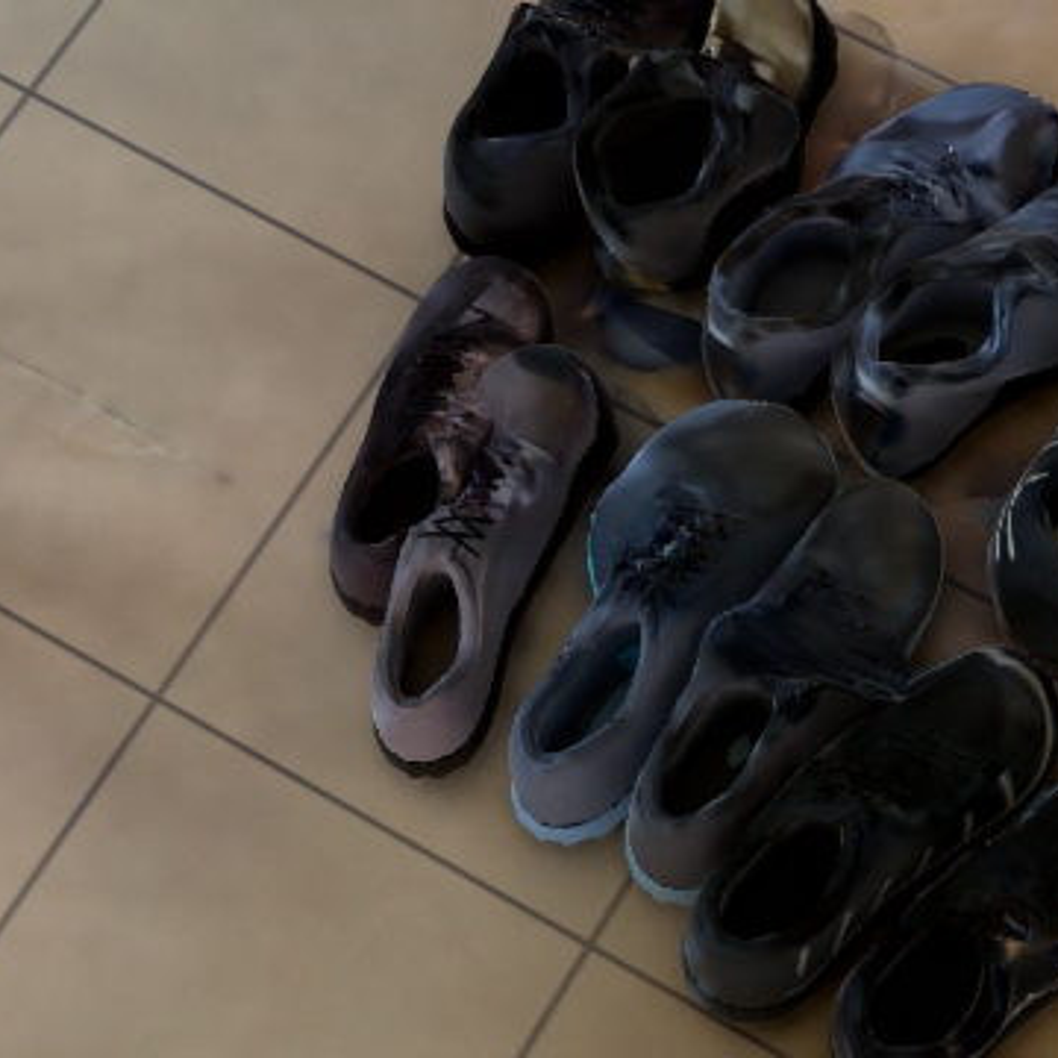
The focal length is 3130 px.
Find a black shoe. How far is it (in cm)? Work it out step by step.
Position in the image: (800, 894)
Opposite edges: (687, 987), (1045, 671)
Span in the image = √((1045 − 687)² + (987 − 671)²) = 478 px
Actual span ≈ 27.2 cm
Distance = focal length × actual span ÷ span in the image = 3130 × 27.2 ÷ 478 = 178.1 cm
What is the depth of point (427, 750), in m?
1.784
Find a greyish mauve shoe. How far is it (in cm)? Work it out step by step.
Position in the image: (548, 418)
Opposite edges: (389, 763), (576, 353)
Span in the image = √((576 − 389)² + (763 − 353)²) = 451 px
Actual span ≈ 26.8 cm
Distance = focal length × actual span ÷ span in the image = 3130 × 26.8 ÷ 451 = 186.0 cm
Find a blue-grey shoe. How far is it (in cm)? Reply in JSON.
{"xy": [909, 418], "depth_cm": 183.7}
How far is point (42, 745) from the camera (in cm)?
184.2
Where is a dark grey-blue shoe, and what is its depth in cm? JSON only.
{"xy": [868, 539], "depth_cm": 182.1}
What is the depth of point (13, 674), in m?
1.858
